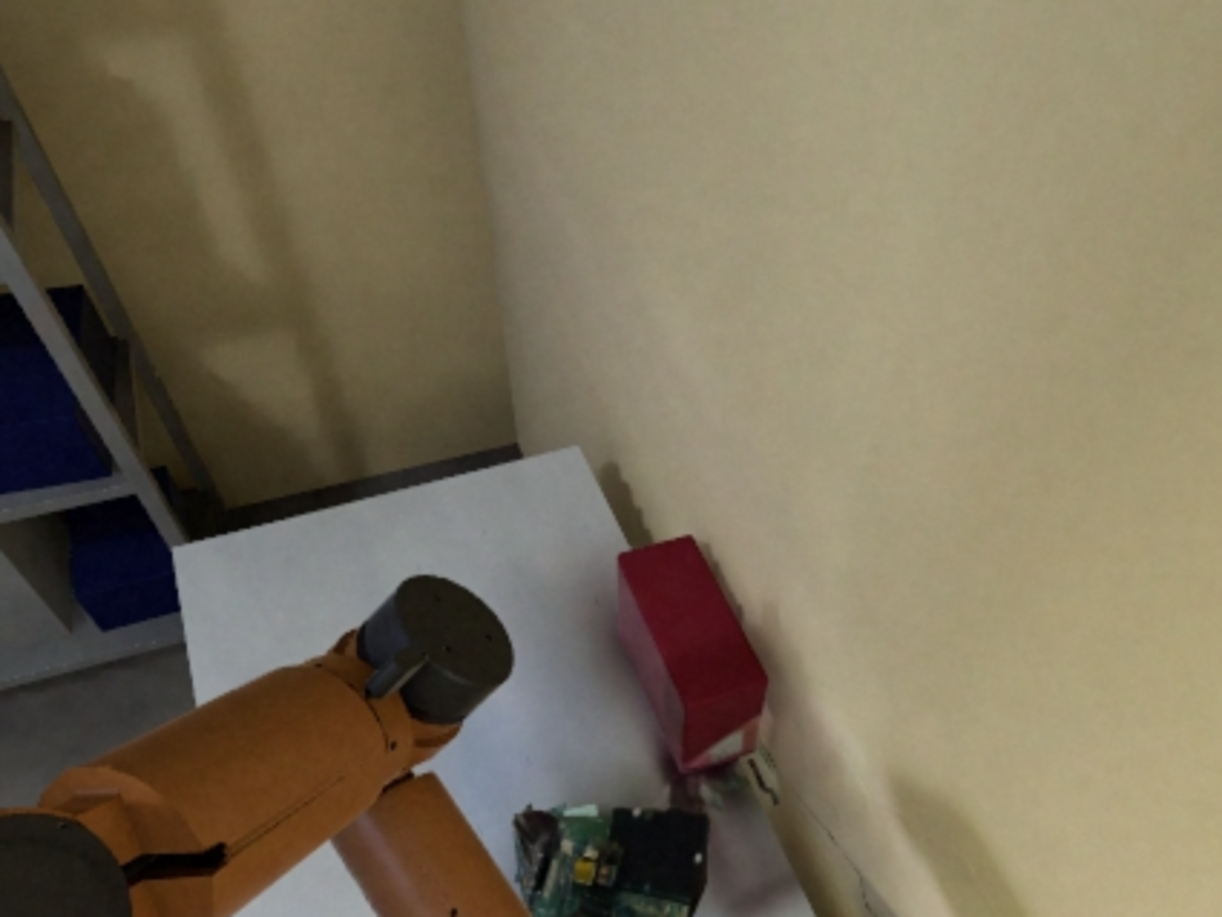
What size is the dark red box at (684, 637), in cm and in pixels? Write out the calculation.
Actual size: about 26.9 cm
Opposite edges: (643, 546), (738, 756)
Size in the image = sqrt((738 - 643)^2 + (756 - 546)^2) = 230 px
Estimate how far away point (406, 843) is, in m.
0.659
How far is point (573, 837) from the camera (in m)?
0.960
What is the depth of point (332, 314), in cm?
197.7
